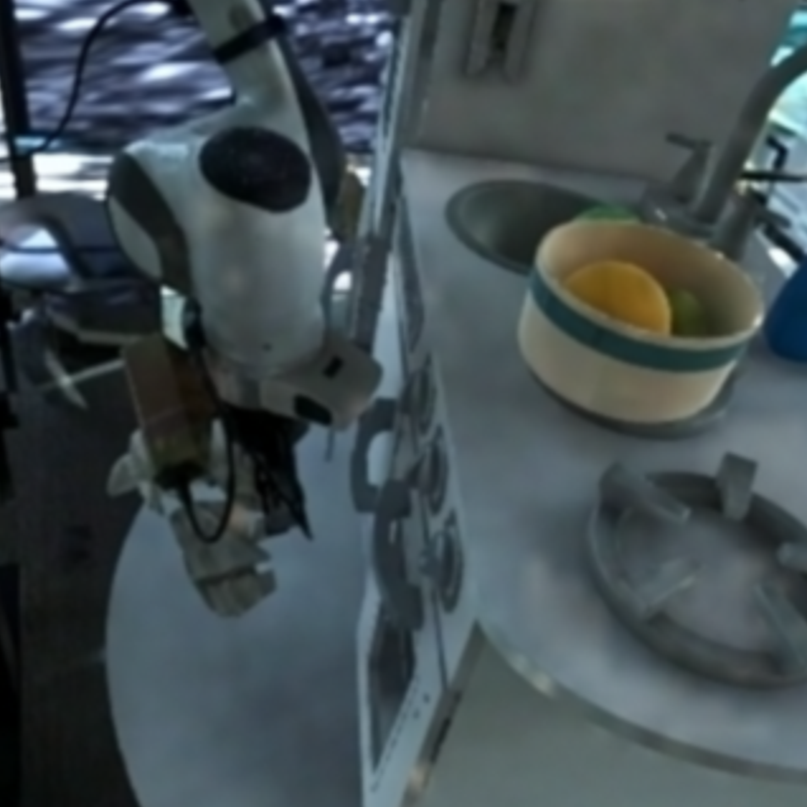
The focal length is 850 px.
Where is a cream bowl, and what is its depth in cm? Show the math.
Location: (620, 364)
Edges: (530, 287), (738, 356)
Apparent size = √((738 - 530)² + (356 - 287)²) = 219 px
Actual size ≈ 11.2 cm
Distance from the camera = focal length · actual size / apparent size = 850 · 11.2 / 219 = 43.5 cm
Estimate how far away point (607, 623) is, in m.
0.396
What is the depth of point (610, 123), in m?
0.740
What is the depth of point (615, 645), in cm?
38.7
